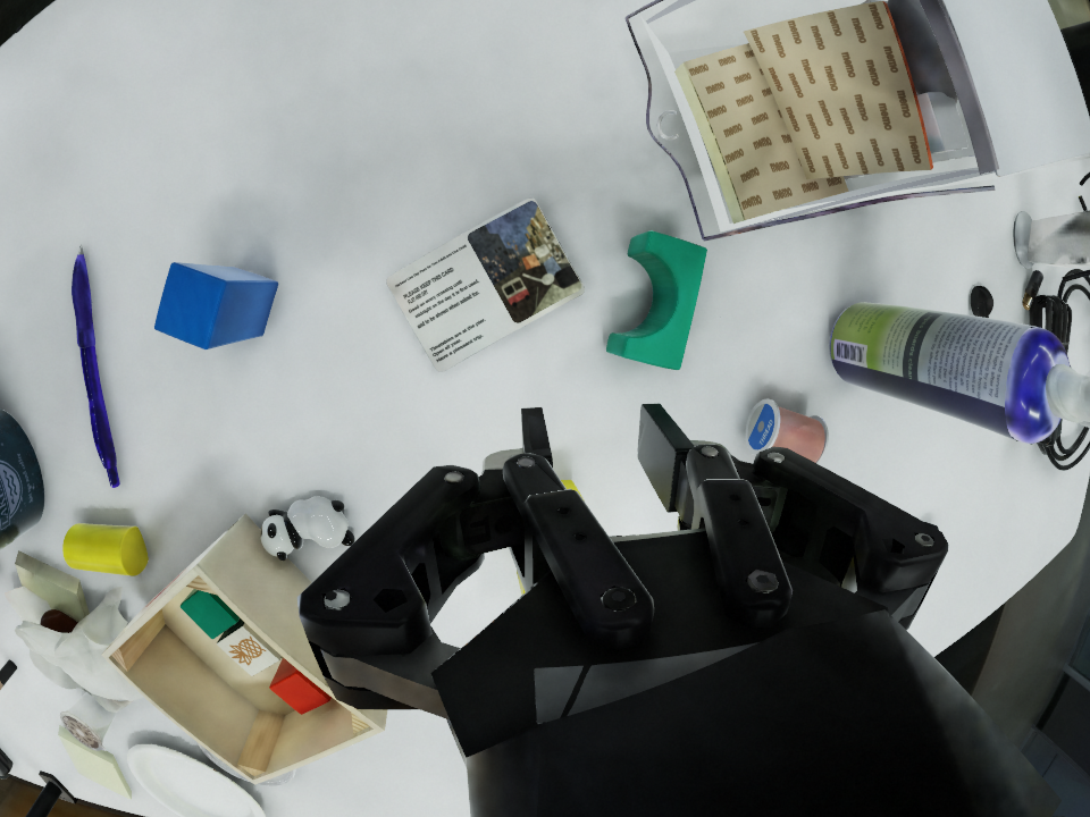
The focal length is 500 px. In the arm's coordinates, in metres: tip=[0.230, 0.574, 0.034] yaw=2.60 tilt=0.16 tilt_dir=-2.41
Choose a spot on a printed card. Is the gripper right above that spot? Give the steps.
Printed card: at (451, 304)
Going straight down, the gripper lands at: (555, 385)
Gap right in the picture: about -0.051 m
Gap up in the picture: about 0.042 m
Picture right, in the arm's axes = (cos(yaw), sin(yaw)) = (cos(2.60), sin(2.60)) = (-0.857, 0.516)
Picture up, in the arm's axes = (-sin(yaw), cos(yaw)) = (-0.516, -0.857)
Move = gap right * picture right + gap up * picture up = -0.051 * (-0.857, 0.516) + 0.042 * (-0.516, -0.857) = (0.022, -0.062) m
Target = tip + move = (0.230, 0.574) + (0.022, -0.062) = (0.252, 0.512) m
Distance to move = sqrt(0.022^2 + (-0.062)^2) = 0.066 m
Lined up (within 0.02 m)? 0.066 >= 0.02, so no
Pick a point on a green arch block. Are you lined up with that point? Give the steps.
Green arch block: at (669, 313)
Going straight down, the gripper lands at: (555, 385)
Gap right in the picture: about 0.050 m
Gap up in the picture: about 0.037 m
Picture right, in the arm's axes = (cos(yaw), sin(yaw)) = (cos(2.60), sin(2.60)) = (-0.857, 0.516)
Picture up, in the arm's axes = (-sin(yaw), cos(yaw)) = (-0.516, -0.857)
Move = gap right * picture right + gap up * picture up = 0.050 * (-0.857, 0.516) + 0.037 * (-0.516, -0.857) = (-0.062, -0.006) m
Target = tip + move = (0.230, 0.574) + (-0.062, -0.006) = (0.168, 0.568) m
Distance to move = sqrt((-0.062)^2 + (-0.006)^2) = 0.062 m
Lined up (within 0.02 m)? 0.062 >= 0.02, so no
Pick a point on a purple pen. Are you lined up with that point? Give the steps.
Purple pen: at (82, 309)
Going straight down, the gripper lands at: (555, 385)
Gap right in the picture: about -0.273 m
Gap up in the picture: about 0.059 m
Picture right, in the arm's axes = (cos(yaw), sin(yaw)) = (cos(2.60), sin(2.60)) = (-0.857, 0.516)
Picture up, in the arm's axes = (-sin(yaw), cos(yaw)) = (-0.516, -0.857)
Move = gap right * picture right + gap up * picture up = -0.273 * (-0.857, 0.516) + 0.059 * (-0.516, -0.857) = (0.204, -0.191) m
Target = tip + move = (0.230, 0.574) + (0.204, -0.191) = (0.434, 0.383) m
Distance to move = sqrt(0.204^2 + (-0.191)^2) = 0.279 m
Lined up (within 0.02 m)? 0.279 >= 0.02, so no
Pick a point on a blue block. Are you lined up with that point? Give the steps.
Blue block: at (190, 318)
Going straight down, the gripper lands at: (555, 385)
Gap right in the picture: about -0.156 m
Gap up in the picture: about 0.046 m
Picture right, in the arm's axes = (cos(yaw), sin(yaw)) = (cos(2.60), sin(2.60)) = (-0.857, 0.516)
Picture up, in the arm's axes = (-sin(yaw), cos(yaw)) = (-0.516, -0.857)
Move = gap right * picture right + gap up * picture up = -0.156 * (-0.857, 0.516) + 0.046 * (-0.516, -0.857) = (0.110, -0.120) m
Target = tip + move = (0.230, 0.574) + (0.110, -0.120) = (0.340, 0.454) m
Distance to move = sqrt(0.110^2 + (-0.120)^2) = 0.163 m
Lined up (within 0.02 m)? 0.163 >= 0.02, so no
